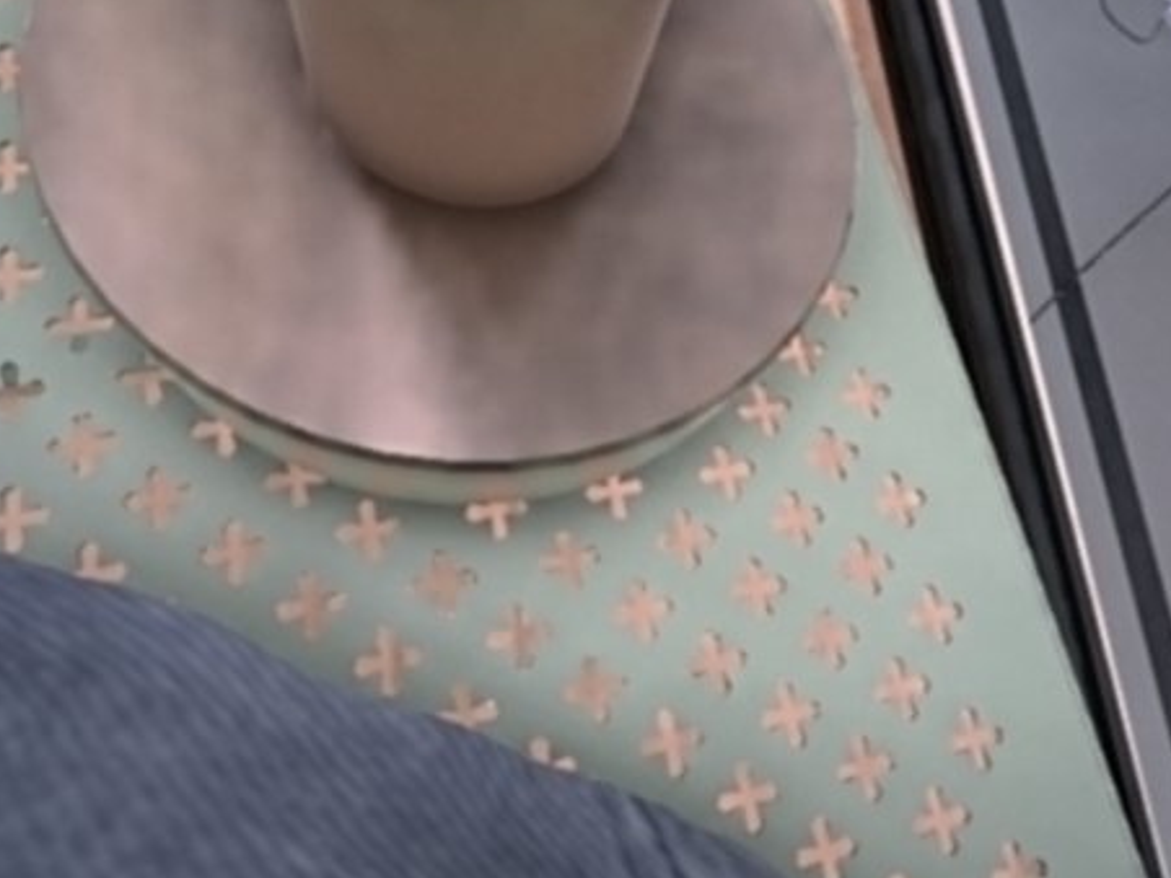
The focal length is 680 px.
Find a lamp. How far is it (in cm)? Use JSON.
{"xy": [558, 112], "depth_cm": 6.6}
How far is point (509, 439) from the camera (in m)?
0.07
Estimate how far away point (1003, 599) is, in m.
0.09
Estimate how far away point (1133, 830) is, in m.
0.22
